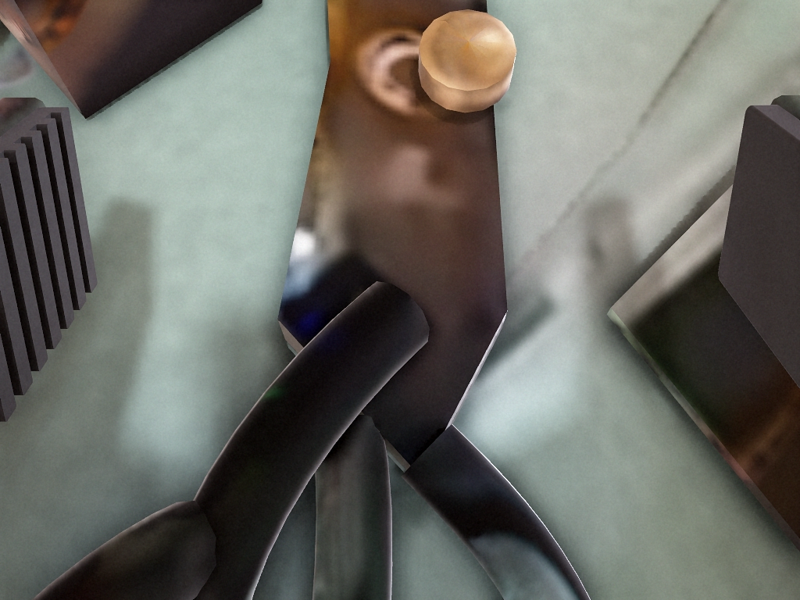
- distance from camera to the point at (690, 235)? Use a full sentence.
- The distance between the lens and the point at (690, 235) is 0.143 m.
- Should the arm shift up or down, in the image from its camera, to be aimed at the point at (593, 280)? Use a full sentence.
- Per the wrist feed, pointing the jaws at the point at (593, 280) needs a move down.
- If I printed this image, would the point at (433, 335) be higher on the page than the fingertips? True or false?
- False.
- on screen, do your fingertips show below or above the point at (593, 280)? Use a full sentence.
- In the 2D image, the fingertips are above the point at (593, 280).
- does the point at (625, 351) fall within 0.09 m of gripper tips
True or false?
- True.
